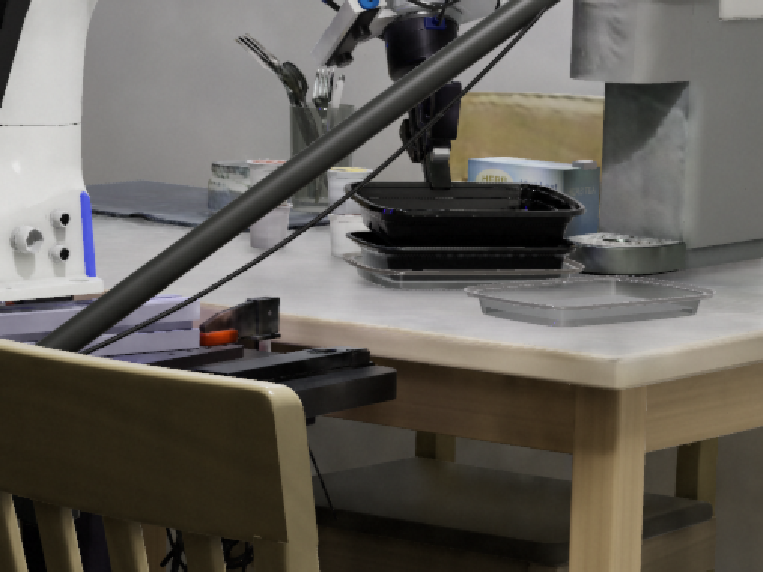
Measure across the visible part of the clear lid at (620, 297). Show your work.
Physical size ~ 23.1 cm
Opposite edges: (481, 308), (716, 291)
Size in the image = sqrt((716 - 481)**2 + (308 - 291)**2) = 236 px
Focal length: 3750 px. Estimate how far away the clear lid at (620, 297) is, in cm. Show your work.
Distance = focal length * physical size / size in the image = 3750 * 23.1 / 236 = 367.1 cm
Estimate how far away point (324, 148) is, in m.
2.855
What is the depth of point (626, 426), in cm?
327.8
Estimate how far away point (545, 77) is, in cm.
434.8
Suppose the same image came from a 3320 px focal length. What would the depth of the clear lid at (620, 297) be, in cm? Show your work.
Distance = focal length * physical size / size in the image = 3320 * 23.1 / 236 = 325.0 cm
